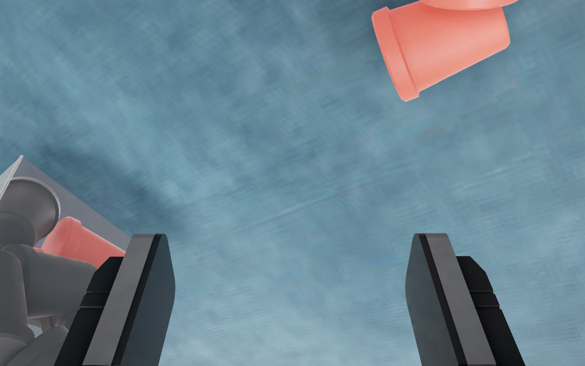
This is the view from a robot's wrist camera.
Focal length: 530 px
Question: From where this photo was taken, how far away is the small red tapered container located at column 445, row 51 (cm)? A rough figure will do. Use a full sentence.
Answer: In this image, the depth of the small red tapered container located at column 445, row 51 is roughly 15 centimetres.

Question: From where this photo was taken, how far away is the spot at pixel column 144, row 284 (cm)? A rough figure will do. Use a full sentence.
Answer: In this image, the depth of the spot at pixel column 144, row 284 is roughly 11 centimetres.

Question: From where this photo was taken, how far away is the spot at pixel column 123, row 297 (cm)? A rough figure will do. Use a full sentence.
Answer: In this image, the depth of the spot at pixel column 123, row 297 is roughly 10 centimetres.

